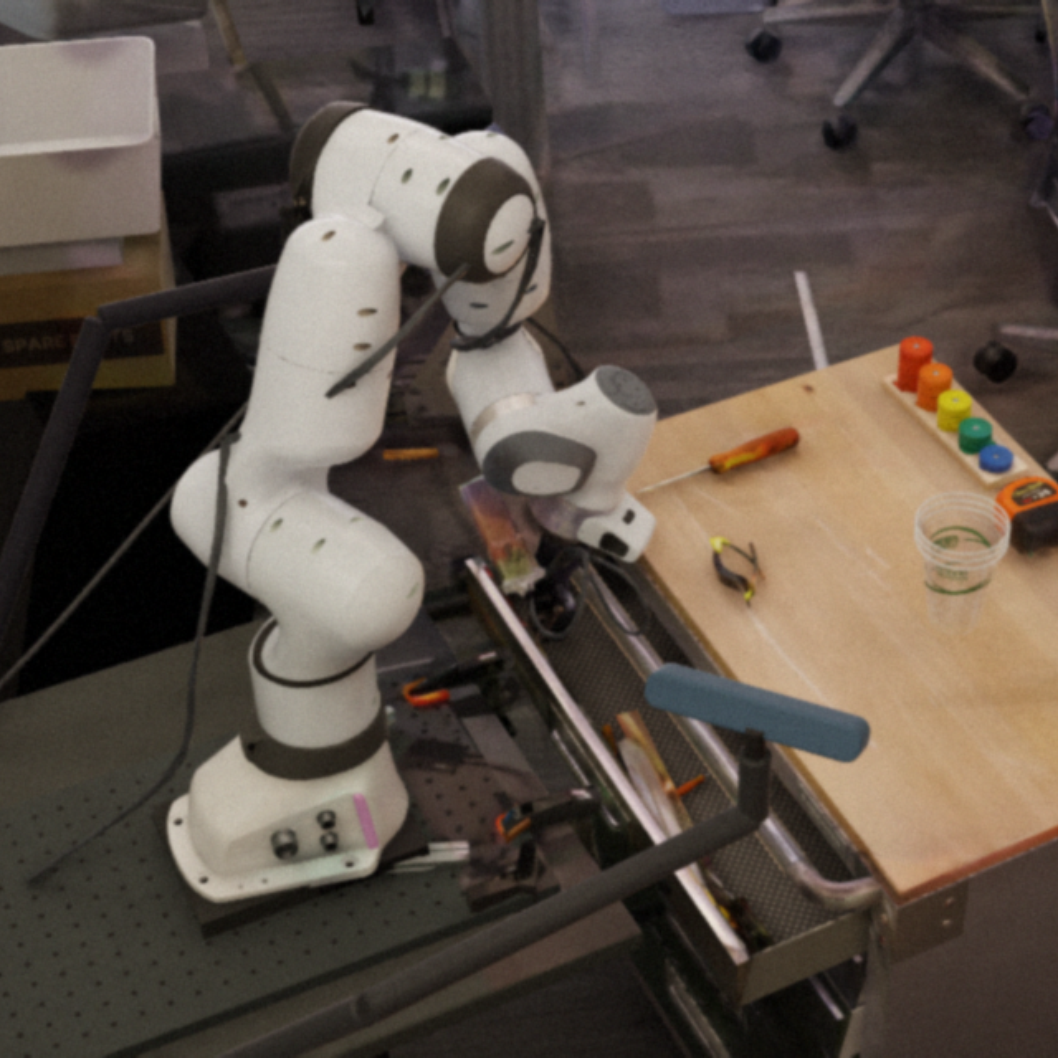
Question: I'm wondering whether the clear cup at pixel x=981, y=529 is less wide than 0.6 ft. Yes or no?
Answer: Yes.

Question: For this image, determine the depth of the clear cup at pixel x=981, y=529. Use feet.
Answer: 7.5 ft.

